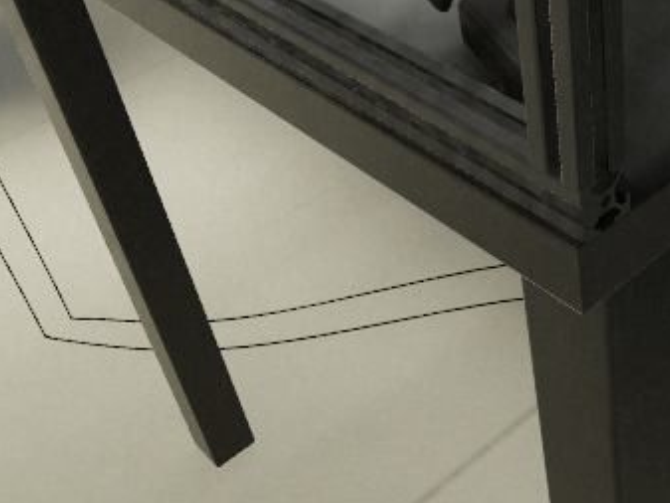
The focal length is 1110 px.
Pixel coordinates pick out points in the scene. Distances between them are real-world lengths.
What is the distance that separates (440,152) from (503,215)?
0.033m

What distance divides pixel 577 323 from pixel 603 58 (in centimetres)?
16.8

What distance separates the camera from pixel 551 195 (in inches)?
12.74

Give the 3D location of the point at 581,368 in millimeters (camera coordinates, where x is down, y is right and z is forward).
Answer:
(48, 100, 445)

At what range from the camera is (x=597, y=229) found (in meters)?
0.315

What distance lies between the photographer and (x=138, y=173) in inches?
39.43

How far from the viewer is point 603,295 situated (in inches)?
13.08

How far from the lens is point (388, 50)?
376 millimetres

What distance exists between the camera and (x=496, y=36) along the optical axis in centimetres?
36.9

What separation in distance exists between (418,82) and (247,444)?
93.4 centimetres

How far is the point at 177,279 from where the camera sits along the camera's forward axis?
1.082 m

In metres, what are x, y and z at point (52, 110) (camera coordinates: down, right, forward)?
(-0.117, -0.231, 0.957)

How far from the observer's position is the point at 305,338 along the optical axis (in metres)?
1.354

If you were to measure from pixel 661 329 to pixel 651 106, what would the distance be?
0.382 ft

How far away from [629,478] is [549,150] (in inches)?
8.84

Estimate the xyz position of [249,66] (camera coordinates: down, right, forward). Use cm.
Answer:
(-7.2, -3.3, 44.0)

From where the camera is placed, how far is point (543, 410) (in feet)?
1.625
